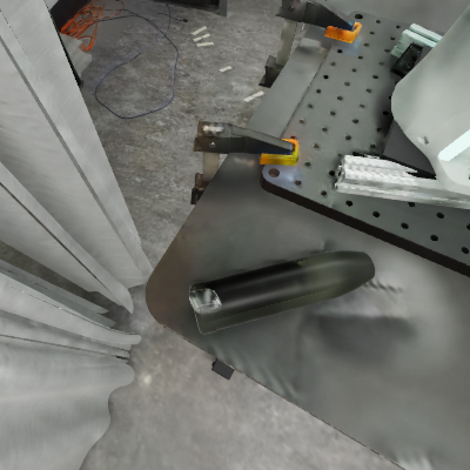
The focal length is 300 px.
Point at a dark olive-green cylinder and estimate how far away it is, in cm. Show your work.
Location: (321, 268)
Opposite edges: (277, 263), (289, 310)
Apparent span = sqrt((289 - 277)^2 + (310 - 263)^2) = 49 px
Actual span ≈ 3.7 cm
Distance from the camera = focal length * actual span / apparent span = 300 * 3.7 / 49 = 22.7 cm
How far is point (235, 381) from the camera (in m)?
1.10
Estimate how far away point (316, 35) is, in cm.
41.2
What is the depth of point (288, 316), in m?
0.26
